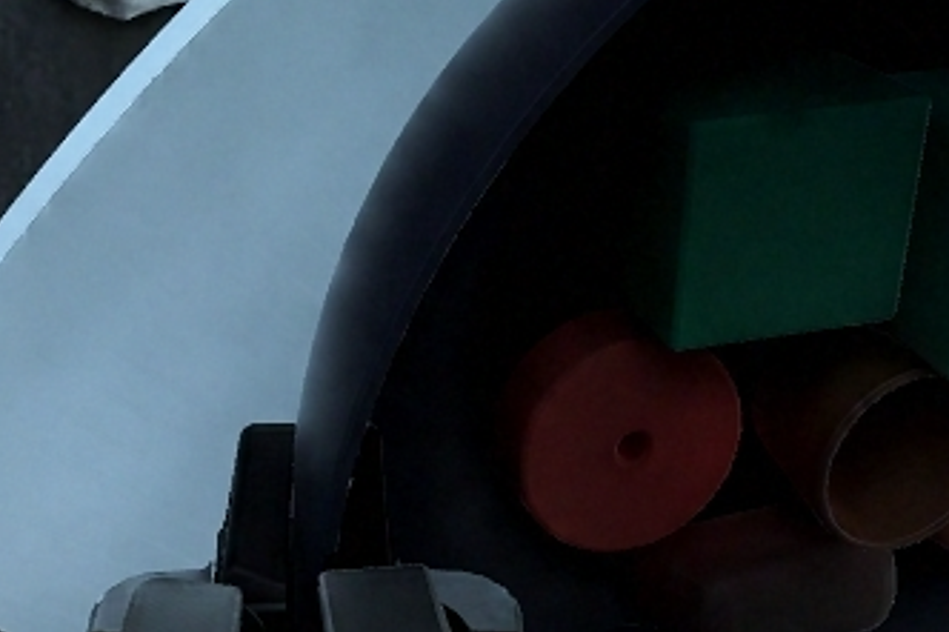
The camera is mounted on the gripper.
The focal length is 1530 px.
Input: If the end effector should aim straight at the green block located at (813, 152), what in-plane move is needed (metres)? No need to be exact.
Output: 0.06 meters right, 0.03 meters up
Input: What's the straight-line gap from fingertip to the red disc located at (656, 413) (metres)? No need to be exact.
Output: 0.06 meters
Input: how far do the fingers have to go forward to get to the green block located at (813, 152)
I need it in metres. No need to be exact.
Output: 0.03 meters
